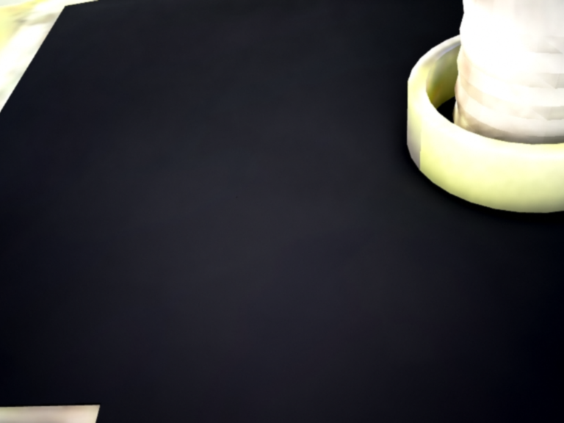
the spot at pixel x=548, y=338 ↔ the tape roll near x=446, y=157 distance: 81 mm
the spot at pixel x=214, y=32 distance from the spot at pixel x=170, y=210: 175 mm
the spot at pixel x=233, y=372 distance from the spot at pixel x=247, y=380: 6 mm
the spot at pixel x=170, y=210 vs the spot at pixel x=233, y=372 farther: the spot at pixel x=170, y=210
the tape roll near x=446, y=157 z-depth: 237 mm
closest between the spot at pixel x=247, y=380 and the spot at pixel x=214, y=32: the spot at pixel x=247, y=380
